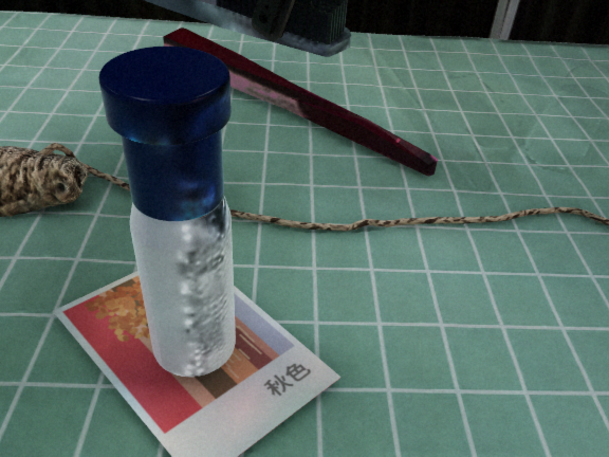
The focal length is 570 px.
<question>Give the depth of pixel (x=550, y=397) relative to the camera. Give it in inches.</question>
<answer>12.4 inches.</answer>
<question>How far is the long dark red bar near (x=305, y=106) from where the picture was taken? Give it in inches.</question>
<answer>Roughly 20.9 inches.</answer>
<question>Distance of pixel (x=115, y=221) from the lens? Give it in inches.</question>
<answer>Pixel (x=115, y=221) sits about 16.2 inches away.</answer>
